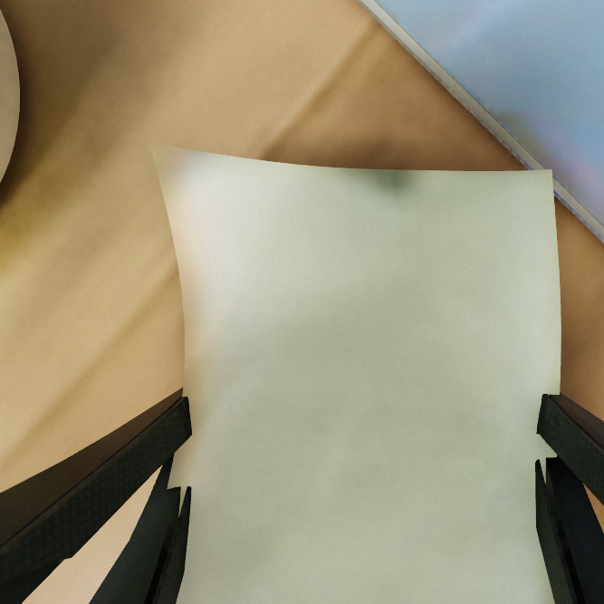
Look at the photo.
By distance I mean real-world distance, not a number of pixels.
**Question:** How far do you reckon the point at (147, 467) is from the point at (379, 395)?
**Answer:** 5.0 cm.

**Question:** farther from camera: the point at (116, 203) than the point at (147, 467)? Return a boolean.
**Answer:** True

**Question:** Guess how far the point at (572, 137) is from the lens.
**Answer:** 11.4 cm.

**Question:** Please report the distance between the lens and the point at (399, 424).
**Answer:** 8.7 cm.

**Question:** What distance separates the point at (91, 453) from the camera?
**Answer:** 7.3 cm.

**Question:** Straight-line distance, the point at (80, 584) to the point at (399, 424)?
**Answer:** 12.4 cm.

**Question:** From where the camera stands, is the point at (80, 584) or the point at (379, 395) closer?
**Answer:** The point at (379, 395).

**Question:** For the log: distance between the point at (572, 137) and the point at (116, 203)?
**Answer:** 14.5 cm.

